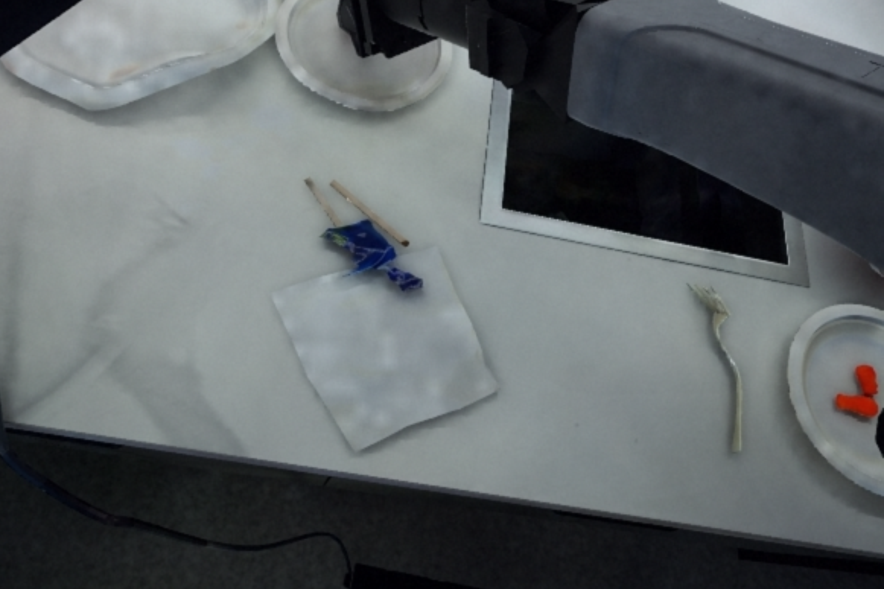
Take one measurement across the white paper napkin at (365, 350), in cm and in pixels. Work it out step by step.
Physical size ~ 12.5 cm
Opposite edges: (307, 376), (463, 308)
Size in pixels = sqrt((463 - 307)**2 + (376 - 308)**2) = 170 px
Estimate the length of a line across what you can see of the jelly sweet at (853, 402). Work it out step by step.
Physical size ~ 3.3 cm
Opposite edges: (835, 398), (877, 409)
Size in pixels = sqrt((877 - 835)**2 + (409 - 398)**2) = 43 px
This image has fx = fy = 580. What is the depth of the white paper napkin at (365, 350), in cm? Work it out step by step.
Distance = focal length * physical size / size in pixels = 580 * 12.5 / 170 = 42.6 cm
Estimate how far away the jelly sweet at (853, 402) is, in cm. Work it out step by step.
Distance = focal length * physical size / size in pixels = 580 * 3.3 / 43 = 44.5 cm
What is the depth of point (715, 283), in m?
0.479
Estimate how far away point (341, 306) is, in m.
0.422
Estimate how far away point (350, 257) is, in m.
0.440
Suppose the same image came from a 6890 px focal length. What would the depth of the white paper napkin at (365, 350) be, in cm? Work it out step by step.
Distance = focal length * physical size / size in pixels = 6890 * 12.5 / 170 = 506.6 cm
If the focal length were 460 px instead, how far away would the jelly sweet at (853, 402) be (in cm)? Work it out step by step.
Distance = focal length * physical size / size in pixels = 460 * 3.3 / 43 = 35.3 cm
